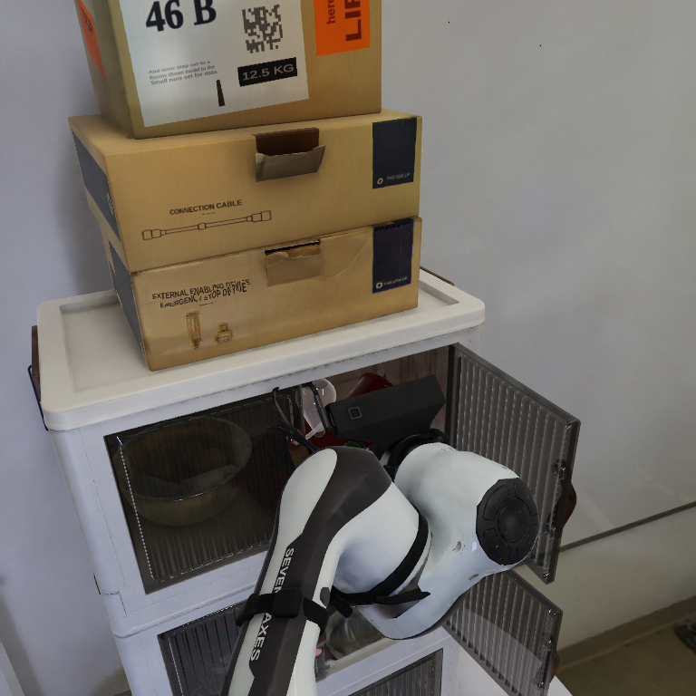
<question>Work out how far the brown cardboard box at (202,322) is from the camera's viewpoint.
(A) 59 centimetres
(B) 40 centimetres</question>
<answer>A</answer>
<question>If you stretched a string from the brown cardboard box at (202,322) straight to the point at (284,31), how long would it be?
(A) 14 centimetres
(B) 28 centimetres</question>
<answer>B</answer>
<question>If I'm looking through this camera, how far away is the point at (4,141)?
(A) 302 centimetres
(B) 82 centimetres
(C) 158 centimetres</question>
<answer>B</answer>
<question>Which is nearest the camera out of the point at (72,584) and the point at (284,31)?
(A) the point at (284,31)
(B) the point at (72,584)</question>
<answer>A</answer>
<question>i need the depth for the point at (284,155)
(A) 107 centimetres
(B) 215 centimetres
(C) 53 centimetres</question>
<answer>C</answer>
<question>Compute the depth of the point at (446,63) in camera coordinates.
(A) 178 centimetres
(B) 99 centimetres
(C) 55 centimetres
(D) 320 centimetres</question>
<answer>B</answer>
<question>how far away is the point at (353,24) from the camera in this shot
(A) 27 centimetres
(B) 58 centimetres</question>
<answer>B</answer>
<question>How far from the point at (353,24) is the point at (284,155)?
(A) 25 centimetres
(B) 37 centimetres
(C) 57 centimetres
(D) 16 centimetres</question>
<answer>D</answer>
